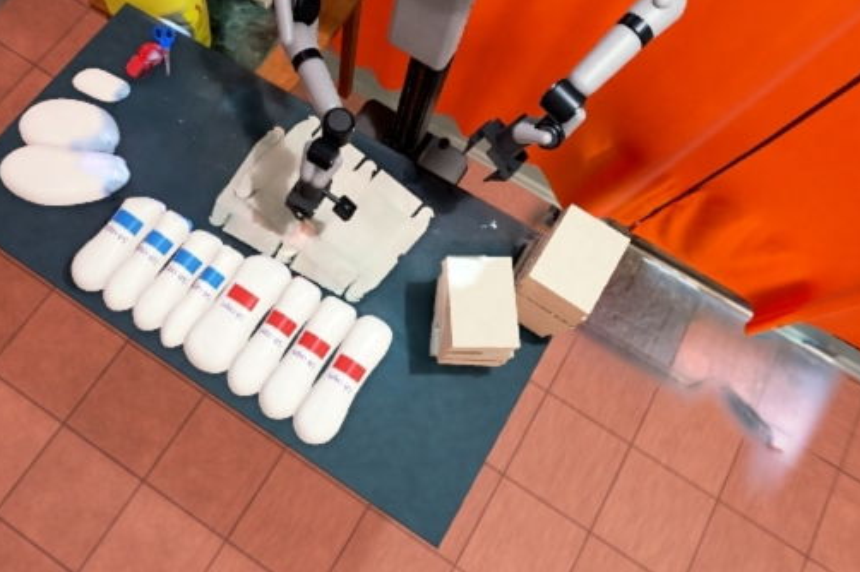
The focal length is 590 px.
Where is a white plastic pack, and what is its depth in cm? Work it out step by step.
Pixel: (79, 120)
Opposite edges: (20, 120), (117, 129)
Size in the image = √((117 − 20)² + (129 − 120)²) = 97 px
Actual size ≈ 23.1 cm
Depth = focal length × actual size ÷ size in the image = 590 × 23.1 ÷ 97 = 140.5 cm
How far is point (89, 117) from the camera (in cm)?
145.9
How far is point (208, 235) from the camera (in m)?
1.380
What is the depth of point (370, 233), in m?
1.448
